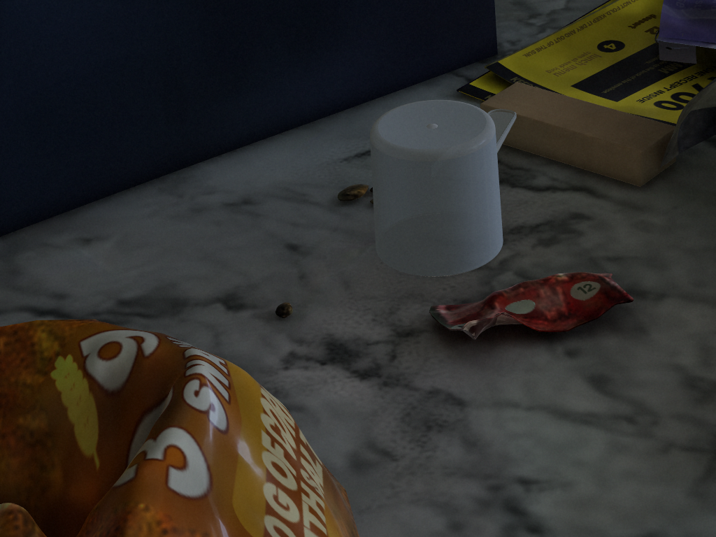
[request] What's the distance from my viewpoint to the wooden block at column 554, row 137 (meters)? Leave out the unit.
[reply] 0.650
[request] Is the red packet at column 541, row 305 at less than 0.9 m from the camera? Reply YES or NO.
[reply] YES
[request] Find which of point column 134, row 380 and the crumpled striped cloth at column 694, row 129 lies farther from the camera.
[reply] crumpled striped cloth at column 694, row 129
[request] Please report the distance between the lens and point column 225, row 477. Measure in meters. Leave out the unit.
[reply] 0.369
